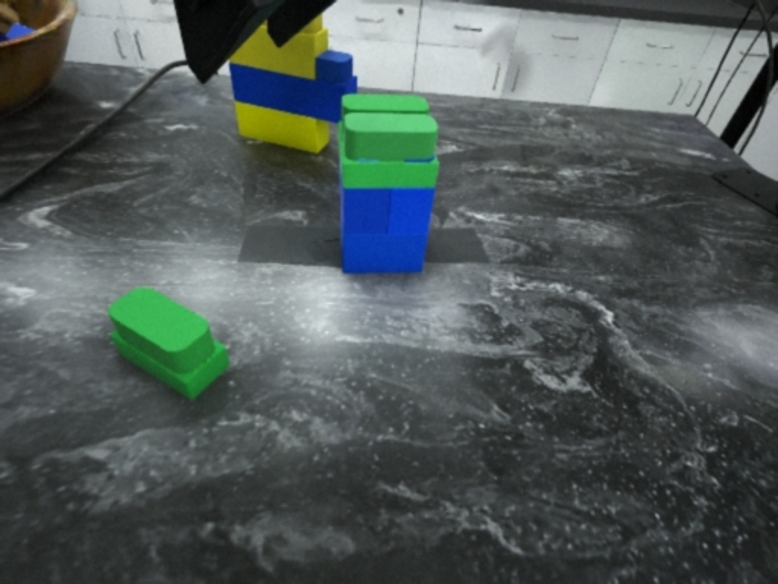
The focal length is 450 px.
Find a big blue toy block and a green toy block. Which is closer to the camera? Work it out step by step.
Big blue toy block: at (370, 247), depth ≈ 33.7 cm
Green toy block: at (178, 338), depth ≈ 24.7 cm
Compare the depths: 24.7 < 33.7
Closer to the camera: green toy block
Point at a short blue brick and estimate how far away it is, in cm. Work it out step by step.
Location: (356, 219)
Edge pixels: (340, 194), (388, 194)
Size in pixels = 388 - 340 = 48 px
Physical size ≈ 3.3 cm
Distance = focal length * physical size / size in pixels = 450 * 3.3 / 48 = 30.9 cm
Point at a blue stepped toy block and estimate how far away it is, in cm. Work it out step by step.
Location: (266, 92)
Edge pixels: (232, 86), (357, 86)
Size in pixels = 357 - 232 = 125 px
Physical size ≈ 13.1 cm
Distance = focal length * physical size / size in pixels = 450 * 13.1 / 125 = 47.2 cm
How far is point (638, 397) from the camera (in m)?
0.288
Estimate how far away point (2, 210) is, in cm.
37.7
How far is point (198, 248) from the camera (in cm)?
36.1
